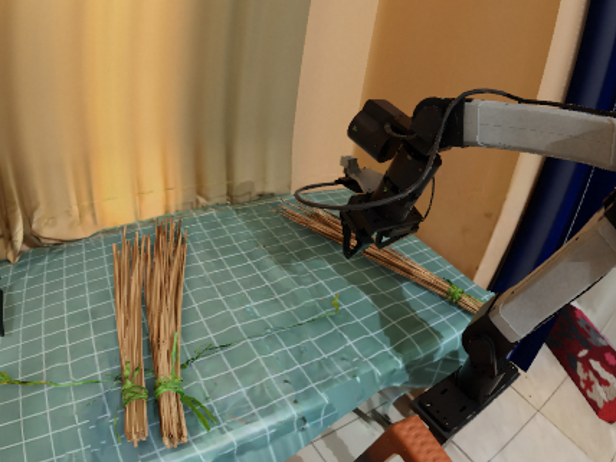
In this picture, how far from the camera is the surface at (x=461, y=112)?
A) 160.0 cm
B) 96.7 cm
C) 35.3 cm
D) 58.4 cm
C
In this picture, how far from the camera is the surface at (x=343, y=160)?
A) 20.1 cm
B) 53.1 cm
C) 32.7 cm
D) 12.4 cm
B
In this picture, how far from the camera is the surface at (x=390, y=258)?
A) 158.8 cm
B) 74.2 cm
B
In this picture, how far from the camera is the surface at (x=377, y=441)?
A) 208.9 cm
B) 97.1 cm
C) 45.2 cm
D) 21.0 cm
C
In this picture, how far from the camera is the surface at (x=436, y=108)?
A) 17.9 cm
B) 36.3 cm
B
